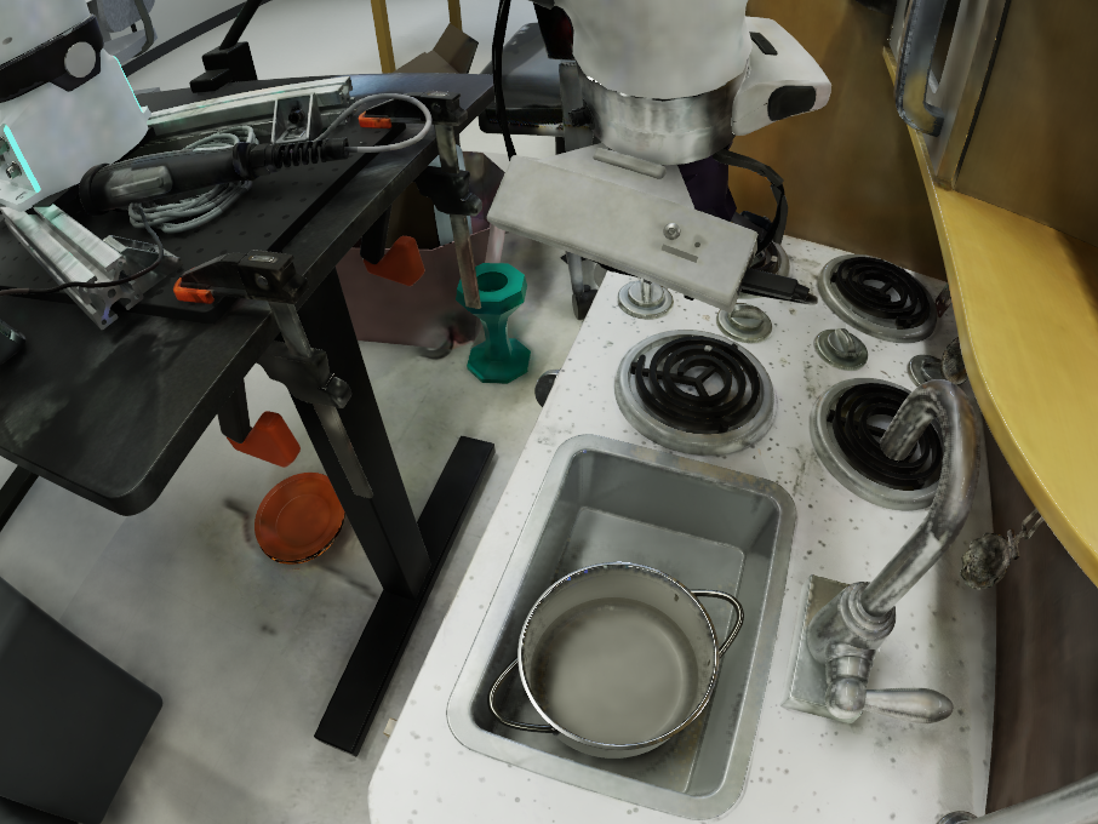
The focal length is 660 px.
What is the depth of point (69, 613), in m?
1.039
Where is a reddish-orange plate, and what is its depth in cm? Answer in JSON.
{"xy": [301, 524], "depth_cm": 111.9}
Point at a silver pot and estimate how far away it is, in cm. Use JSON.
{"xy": [646, 652], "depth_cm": 46.9}
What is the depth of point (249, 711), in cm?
93.9
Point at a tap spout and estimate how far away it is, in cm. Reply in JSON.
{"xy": [961, 496], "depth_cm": 25.2}
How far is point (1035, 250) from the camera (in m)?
0.259
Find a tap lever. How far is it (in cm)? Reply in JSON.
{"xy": [850, 703], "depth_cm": 32.5}
